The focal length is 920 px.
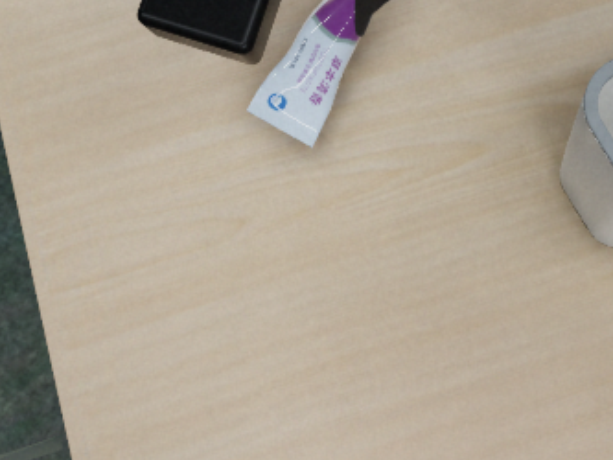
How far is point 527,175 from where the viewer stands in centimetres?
52.7

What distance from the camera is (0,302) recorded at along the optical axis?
1.170 metres

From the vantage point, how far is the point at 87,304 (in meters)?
0.540

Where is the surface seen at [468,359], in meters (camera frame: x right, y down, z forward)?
(0.089, 0.071, 0.507)

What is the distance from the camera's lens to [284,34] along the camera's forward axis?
565mm

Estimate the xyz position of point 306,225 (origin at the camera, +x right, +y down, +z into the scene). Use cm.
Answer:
(0.0, -0.3, 53.5)

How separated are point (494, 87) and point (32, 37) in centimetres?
28.9

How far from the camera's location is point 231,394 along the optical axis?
51.8 cm

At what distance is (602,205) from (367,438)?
177 millimetres

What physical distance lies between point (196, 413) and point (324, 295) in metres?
0.096

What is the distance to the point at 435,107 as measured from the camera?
0.543 m

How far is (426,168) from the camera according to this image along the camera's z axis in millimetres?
535

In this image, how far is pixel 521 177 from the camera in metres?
0.527

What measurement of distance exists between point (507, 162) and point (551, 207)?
0.118 ft

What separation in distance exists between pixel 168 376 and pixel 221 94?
0.170 metres

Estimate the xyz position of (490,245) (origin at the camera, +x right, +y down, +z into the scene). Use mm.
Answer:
(105, 9, 520)

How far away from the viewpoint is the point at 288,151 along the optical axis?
0.547 meters
